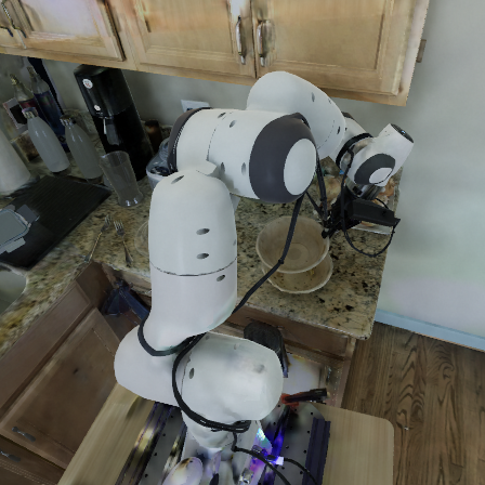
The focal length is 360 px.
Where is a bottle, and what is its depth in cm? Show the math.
Position in the image: (86, 149)
Edge pixels: (65, 114), (99, 183)
Apparent span = √((99 − 65)² + (183 − 114)²) = 77 px
Physical span ≈ 28.0 cm
Depth = focal length × physical span / apparent span = 360 × 28.0 / 77 = 130.9 cm
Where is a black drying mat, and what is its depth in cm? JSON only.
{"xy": [52, 222], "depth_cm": 126.5}
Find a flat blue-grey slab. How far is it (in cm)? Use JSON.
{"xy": [2, 225], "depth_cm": 123.9}
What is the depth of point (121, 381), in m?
0.522
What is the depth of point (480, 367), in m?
1.814
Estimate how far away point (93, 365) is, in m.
1.351
